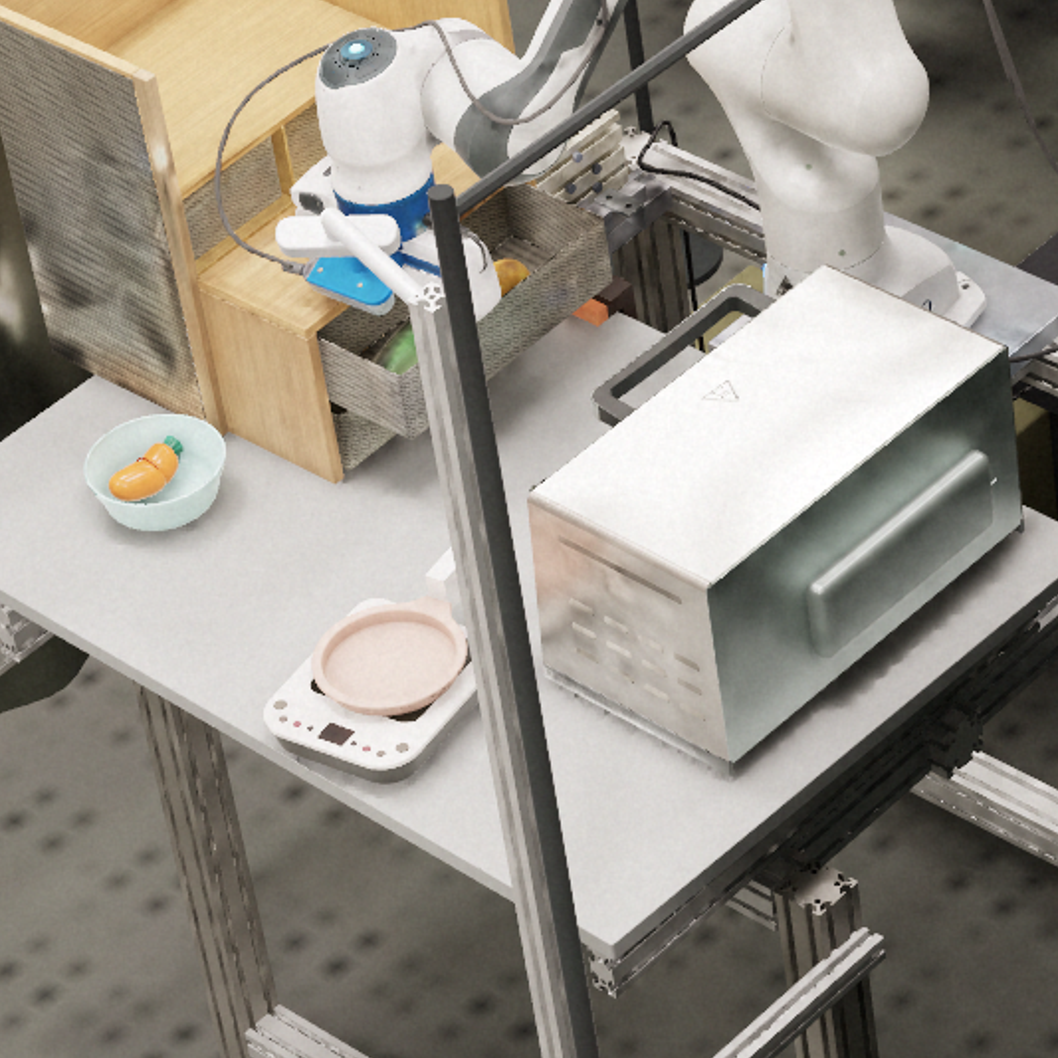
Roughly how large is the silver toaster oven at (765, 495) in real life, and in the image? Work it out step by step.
Actual size ≈ 46.0 cm
Edges: (547, 677), (968, 328)
Apparent size = √((968 - 547)² + (677 - 328)²) = 547 px
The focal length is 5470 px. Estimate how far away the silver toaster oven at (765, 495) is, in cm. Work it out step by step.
Distance = focal length × actual size / apparent size = 5470 × 46.0 / 547 = 460.0 cm
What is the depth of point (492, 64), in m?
4.640
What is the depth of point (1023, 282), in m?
5.153
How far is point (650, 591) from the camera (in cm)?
446.1
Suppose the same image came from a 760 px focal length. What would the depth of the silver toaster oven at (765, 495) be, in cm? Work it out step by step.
Distance = focal length × actual size / apparent size = 760 × 46.0 / 547 = 63.9 cm
